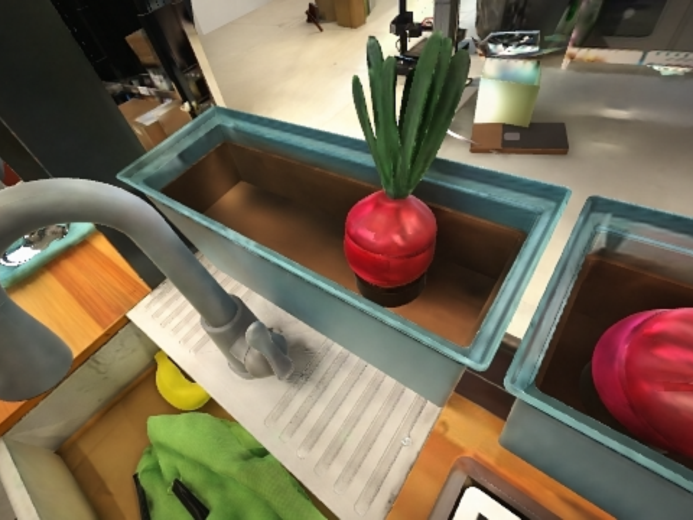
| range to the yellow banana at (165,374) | 38.0cm |
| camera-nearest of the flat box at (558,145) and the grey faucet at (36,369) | The grey faucet |
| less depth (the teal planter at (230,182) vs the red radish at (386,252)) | The red radish |
